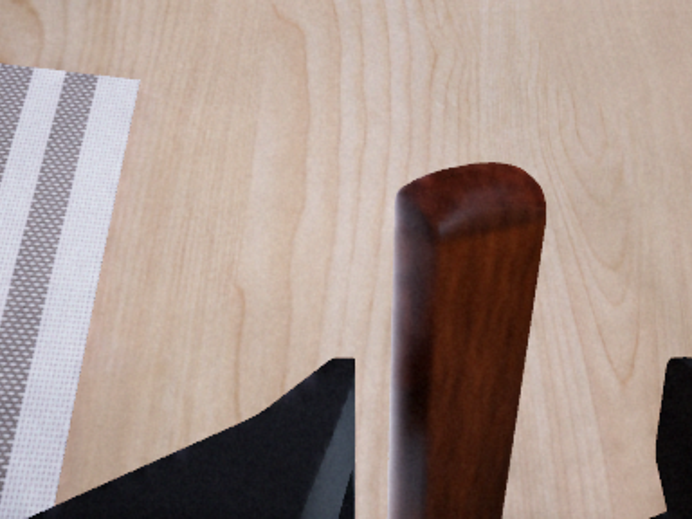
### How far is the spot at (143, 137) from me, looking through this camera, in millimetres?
roughly 369 mm

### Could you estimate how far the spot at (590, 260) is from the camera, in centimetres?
roughly 37.0 cm

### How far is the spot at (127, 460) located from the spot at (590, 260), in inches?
roughly 6.9 in

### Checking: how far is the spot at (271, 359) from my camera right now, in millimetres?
roughly 327 mm

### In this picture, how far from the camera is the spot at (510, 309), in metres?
roughly 0.114 m

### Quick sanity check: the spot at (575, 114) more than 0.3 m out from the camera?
yes

